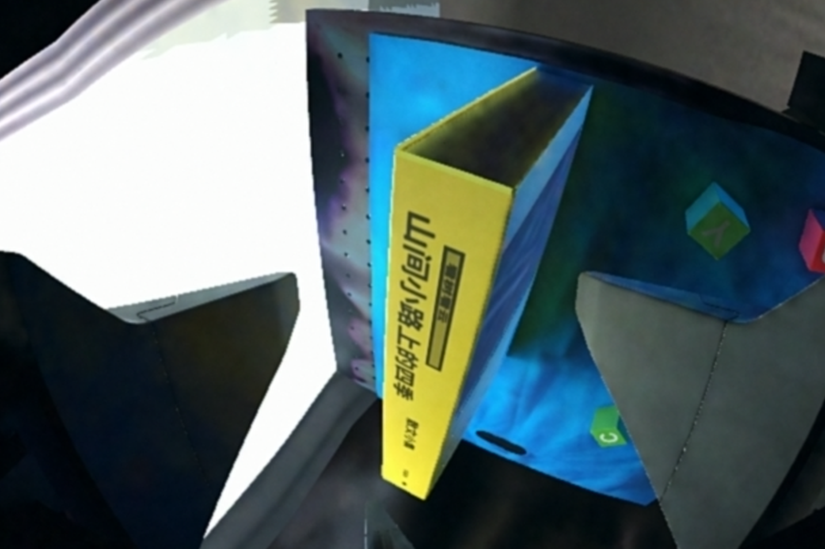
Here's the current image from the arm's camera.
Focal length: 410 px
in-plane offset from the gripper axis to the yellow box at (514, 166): right by 24mm; up by 29mm
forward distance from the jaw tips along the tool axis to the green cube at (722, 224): 107mm
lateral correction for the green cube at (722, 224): right
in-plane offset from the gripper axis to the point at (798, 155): right by 226mm; up by 41mm
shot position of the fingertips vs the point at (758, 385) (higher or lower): higher
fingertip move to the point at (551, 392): right by 118mm; down by 213mm; forward by 246mm
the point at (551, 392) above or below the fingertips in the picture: below
